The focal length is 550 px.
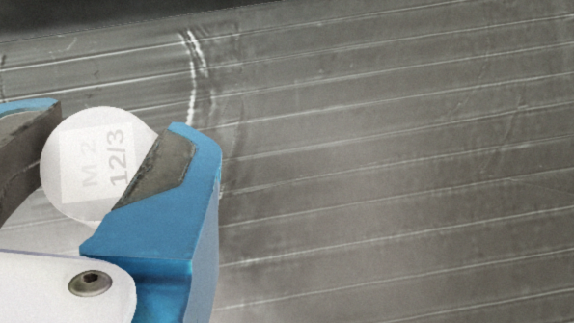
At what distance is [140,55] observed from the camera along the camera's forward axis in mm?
272

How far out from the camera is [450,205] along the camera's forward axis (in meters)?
0.26

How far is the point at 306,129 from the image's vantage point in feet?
0.86

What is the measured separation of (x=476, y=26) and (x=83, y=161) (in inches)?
7.92

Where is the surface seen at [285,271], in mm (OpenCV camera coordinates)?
(-1, 49, 247)

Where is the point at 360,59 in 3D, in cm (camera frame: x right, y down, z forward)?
(3.6, -5.1, 27.3)

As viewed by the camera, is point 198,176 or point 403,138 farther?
point 403,138

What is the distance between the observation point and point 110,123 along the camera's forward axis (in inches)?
7.24

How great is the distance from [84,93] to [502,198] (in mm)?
204

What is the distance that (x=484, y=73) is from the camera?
0.27 metres

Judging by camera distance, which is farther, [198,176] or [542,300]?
[542,300]

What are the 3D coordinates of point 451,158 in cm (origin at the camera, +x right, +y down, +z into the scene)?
(7.8, -0.1, 26.1)

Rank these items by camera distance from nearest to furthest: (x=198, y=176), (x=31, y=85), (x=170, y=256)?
(x=170, y=256) → (x=198, y=176) → (x=31, y=85)

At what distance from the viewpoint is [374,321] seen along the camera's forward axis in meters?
0.24

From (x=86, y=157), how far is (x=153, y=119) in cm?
8.4

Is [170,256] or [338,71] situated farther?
[338,71]

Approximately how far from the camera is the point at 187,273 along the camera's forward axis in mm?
116

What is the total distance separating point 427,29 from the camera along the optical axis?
277 millimetres

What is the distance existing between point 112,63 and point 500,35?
194mm

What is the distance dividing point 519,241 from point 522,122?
5.7 centimetres

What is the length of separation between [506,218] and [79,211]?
184 millimetres

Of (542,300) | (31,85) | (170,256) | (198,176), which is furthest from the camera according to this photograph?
(31,85)

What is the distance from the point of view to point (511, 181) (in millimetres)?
258
